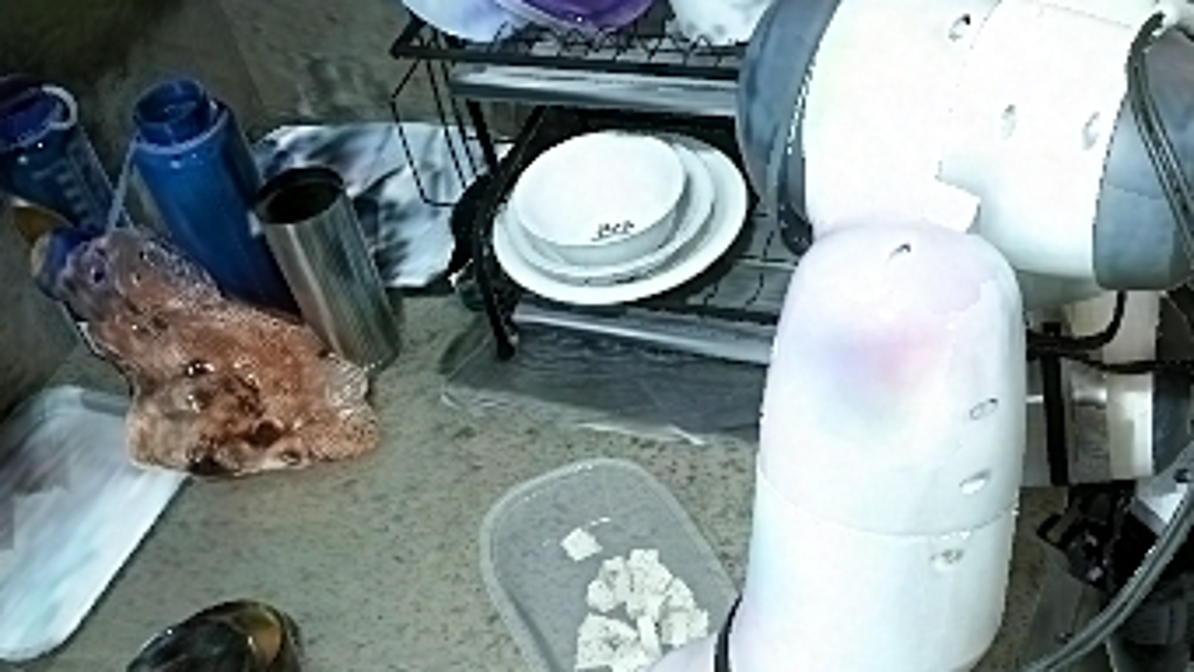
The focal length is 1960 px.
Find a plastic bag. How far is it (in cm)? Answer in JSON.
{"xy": [236, 383], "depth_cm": 166.7}
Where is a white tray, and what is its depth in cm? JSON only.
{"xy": [33, 516], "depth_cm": 167.8}
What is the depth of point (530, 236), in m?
1.67
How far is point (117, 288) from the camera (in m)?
1.61
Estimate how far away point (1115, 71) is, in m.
0.76
